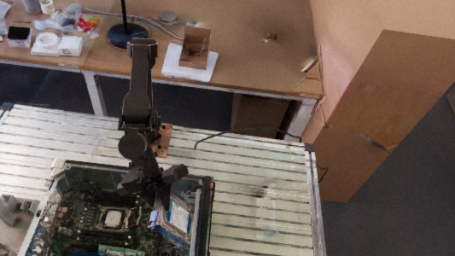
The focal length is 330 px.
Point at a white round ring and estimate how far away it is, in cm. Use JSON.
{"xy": [47, 45], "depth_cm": 153.9}
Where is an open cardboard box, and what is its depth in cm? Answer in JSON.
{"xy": [196, 37], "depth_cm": 160.0}
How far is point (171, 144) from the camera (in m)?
1.23
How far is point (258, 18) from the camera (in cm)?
189.8
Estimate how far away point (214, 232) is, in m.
1.05
